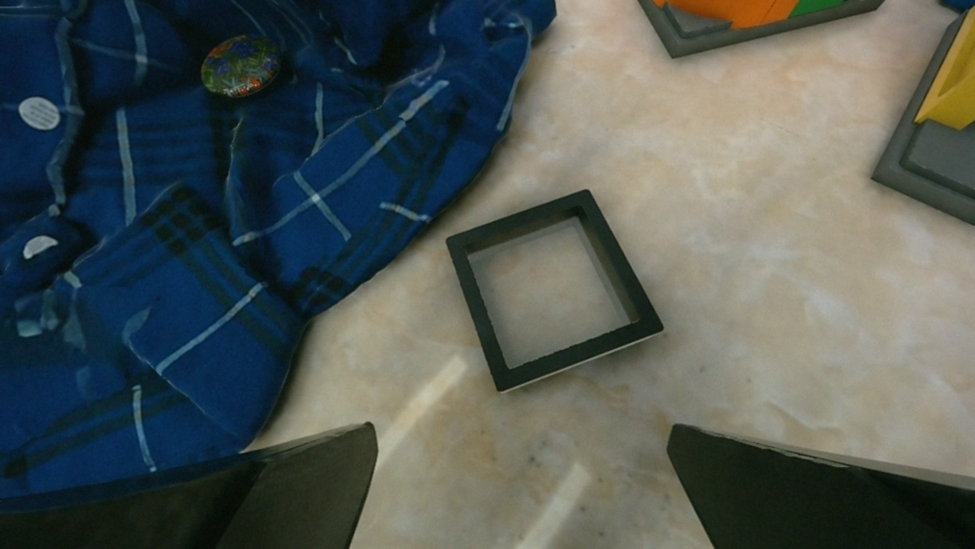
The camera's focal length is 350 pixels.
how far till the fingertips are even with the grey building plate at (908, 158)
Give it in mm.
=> I'd say 96 millimetres.
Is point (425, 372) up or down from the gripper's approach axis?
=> To aim directly at point (425, 372), the end effector must shift, in its own frame, down.
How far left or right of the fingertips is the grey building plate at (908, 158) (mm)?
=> Probably 184 millimetres to the right.
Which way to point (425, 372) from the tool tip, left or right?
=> Left.
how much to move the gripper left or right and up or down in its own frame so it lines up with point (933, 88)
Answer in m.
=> Move 0.213 metres to the right and 0.090 metres up.
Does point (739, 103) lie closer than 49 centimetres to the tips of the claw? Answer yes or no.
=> Yes.
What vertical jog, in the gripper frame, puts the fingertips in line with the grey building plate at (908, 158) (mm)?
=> Go 60 millimetres up.
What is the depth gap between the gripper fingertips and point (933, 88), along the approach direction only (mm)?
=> About 125 millimetres, forward only.
